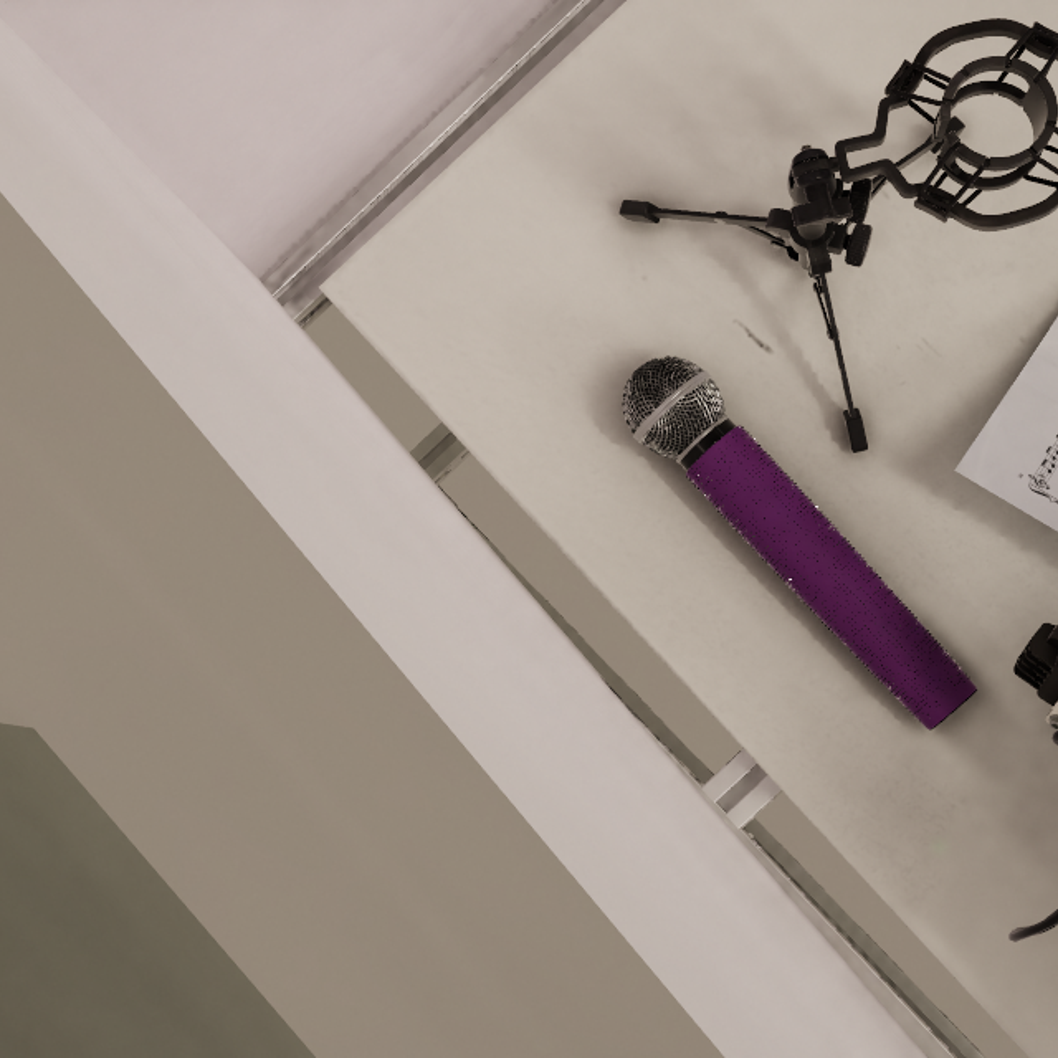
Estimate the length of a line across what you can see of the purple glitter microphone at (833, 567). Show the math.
Real span ~ 23.7 cm
Edge pixels: (636, 370), (966, 700)
Span in the image = sqrt((966 - 636)**2 + (700 - 370)**2) = 467 px
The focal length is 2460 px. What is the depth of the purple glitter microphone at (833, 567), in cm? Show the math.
Depth = focal length * real span / span in the image = 2460 * 23.7 / 467 = 124.8 cm
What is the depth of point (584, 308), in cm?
133.8
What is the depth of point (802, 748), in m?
1.285
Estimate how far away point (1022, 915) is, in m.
1.252
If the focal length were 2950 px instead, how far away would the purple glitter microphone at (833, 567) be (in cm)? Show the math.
Depth = focal length * real span / span in the image = 2950 * 23.7 / 467 = 149.7 cm
